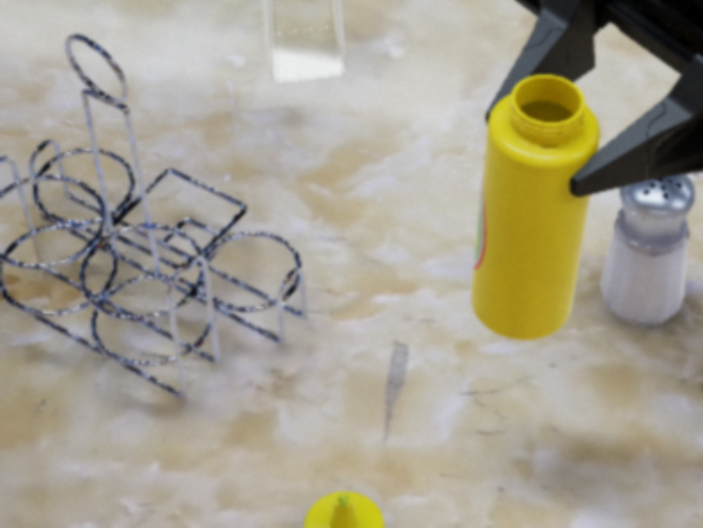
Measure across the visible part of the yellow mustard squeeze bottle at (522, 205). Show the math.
Physical span ≈ 4.7 cm
Edge pixels: (479, 198), (587, 216)
Span in the image = √((587 − 479)² + (216 − 198)²) = 109 px
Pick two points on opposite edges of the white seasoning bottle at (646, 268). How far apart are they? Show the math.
Physical span ≈ 4.2 cm
Edge pixels: (605, 262), (685, 275)
Span in the image = √((685 − 605)² + (275 − 262)²) = 81 px
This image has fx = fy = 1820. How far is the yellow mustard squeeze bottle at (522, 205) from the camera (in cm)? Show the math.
Depth = focal length × physical span / span in the image = 1820 × 4.7 / 109 = 78.5 cm
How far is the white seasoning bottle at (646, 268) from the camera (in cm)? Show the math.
Depth = focal length × physical span / span in the image = 1820 × 4.2 / 81 = 94.4 cm
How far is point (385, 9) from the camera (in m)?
1.117
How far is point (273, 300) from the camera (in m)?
0.960
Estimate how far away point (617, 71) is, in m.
1.094
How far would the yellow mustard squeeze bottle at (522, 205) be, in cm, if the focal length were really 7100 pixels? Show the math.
Depth = focal length × physical span / span in the image = 7100 × 4.7 / 109 = 306.1 cm
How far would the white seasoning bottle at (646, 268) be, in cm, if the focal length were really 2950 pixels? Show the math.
Depth = focal length × physical span / span in the image = 2950 × 4.2 / 81 = 153.0 cm
